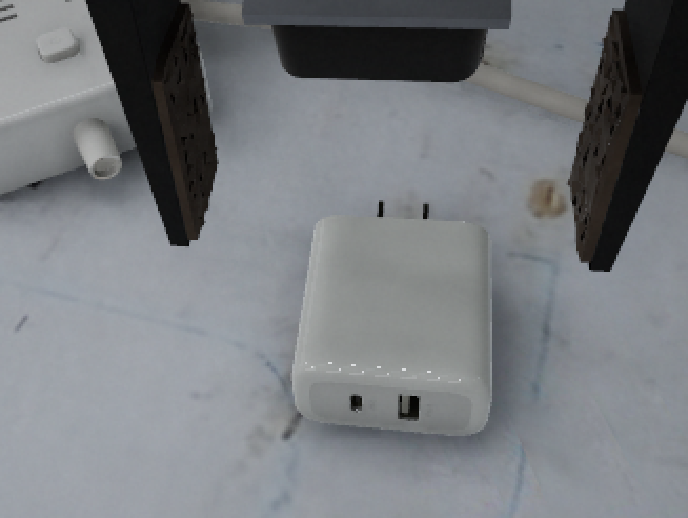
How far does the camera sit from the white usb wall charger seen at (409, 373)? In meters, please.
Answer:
0.203 m
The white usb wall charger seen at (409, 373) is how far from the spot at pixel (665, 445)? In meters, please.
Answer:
0.068 m
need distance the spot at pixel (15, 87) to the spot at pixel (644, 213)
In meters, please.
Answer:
0.198 m
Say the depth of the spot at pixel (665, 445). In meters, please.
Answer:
0.221 m
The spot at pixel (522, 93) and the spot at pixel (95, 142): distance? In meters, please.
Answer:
0.141 m
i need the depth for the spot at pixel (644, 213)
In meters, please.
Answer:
0.267 m
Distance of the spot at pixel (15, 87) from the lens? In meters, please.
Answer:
0.268 m
